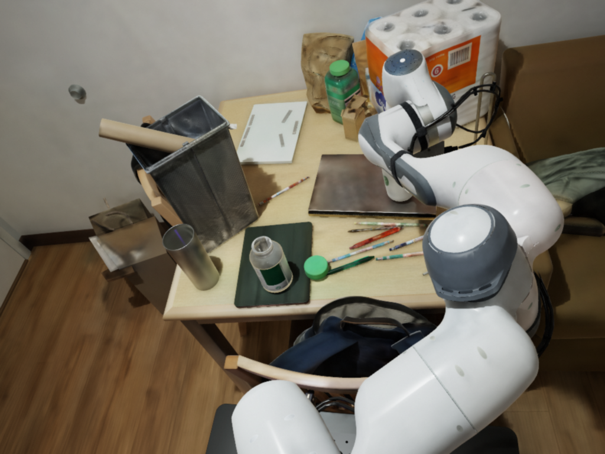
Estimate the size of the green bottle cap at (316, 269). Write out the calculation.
Real span ≈ 6.4 cm
Edges: (313, 255), (319, 279)
Apparent span = √((319 - 313)² + (279 - 255)²) = 25 px
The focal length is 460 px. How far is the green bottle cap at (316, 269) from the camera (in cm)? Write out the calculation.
Depth = focal length · real span / apparent span = 460 · 6.4 / 25 = 117.8 cm
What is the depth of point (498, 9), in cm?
143.5
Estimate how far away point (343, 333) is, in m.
0.99
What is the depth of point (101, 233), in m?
2.01
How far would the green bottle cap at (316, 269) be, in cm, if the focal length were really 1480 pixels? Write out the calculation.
Depth = focal length · real span / apparent span = 1480 · 6.4 / 25 = 378.9 cm
